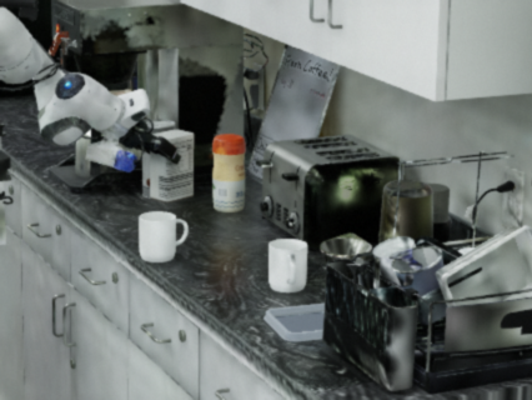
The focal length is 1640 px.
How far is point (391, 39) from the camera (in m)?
2.971
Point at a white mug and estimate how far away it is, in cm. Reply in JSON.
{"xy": [154, 225], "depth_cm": 339.5}
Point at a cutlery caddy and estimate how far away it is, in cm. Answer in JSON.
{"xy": [375, 328], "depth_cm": 276.4}
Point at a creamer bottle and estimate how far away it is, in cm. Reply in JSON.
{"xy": [235, 178], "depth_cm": 377.6}
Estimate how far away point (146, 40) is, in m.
3.901
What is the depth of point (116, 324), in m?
3.658
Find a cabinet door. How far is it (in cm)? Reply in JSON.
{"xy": [96, 368], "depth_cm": 380.9}
